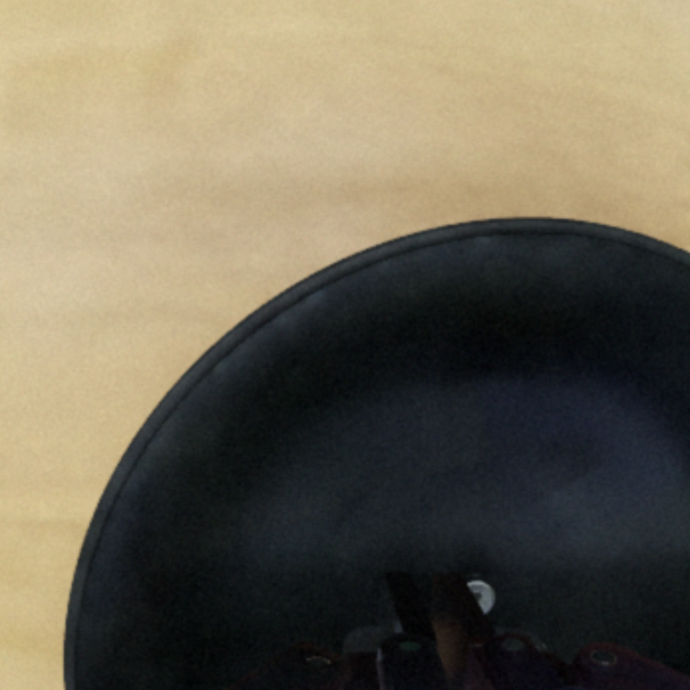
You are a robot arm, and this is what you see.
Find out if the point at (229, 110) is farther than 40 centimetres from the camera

no

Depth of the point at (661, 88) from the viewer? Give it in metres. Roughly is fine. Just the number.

0.20

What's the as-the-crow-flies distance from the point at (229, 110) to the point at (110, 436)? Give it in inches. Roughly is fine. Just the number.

4

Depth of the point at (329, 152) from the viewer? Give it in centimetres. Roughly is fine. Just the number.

19

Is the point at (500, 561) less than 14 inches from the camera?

yes

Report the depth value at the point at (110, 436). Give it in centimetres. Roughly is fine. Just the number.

18

